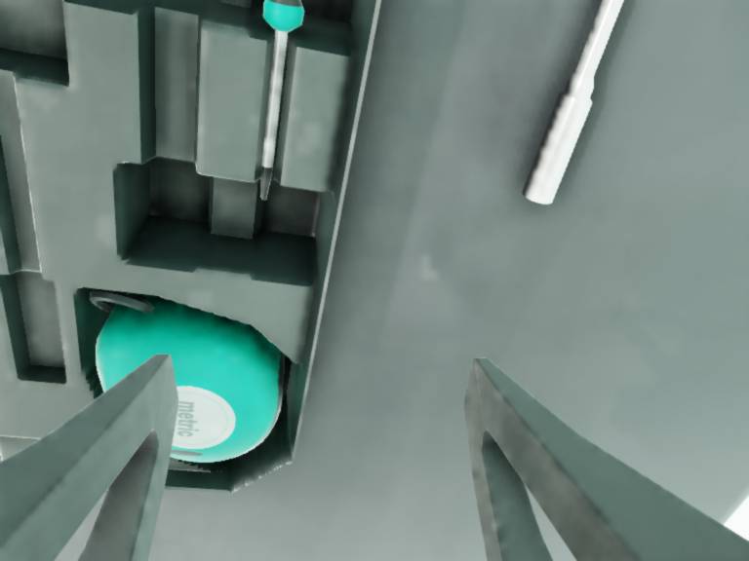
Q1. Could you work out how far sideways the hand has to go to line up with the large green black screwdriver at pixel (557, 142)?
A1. Roughly 7 cm right for the large green black screwdriver at pixel (557, 142).

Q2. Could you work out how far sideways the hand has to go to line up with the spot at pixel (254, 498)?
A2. Roughly 4 cm left for the spot at pixel (254, 498).

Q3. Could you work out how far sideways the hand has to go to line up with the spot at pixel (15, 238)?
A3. Roughly 9 cm left for the spot at pixel (15, 238).

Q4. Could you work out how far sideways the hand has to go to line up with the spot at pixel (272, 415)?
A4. Roughly 2 cm left for the spot at pixel (272, 415).

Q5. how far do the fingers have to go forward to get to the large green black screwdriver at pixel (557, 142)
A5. 7 cm from the fingertips.

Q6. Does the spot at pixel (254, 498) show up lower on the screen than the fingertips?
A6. Yes.

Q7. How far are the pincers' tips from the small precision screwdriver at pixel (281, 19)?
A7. The gap is 8 cm.

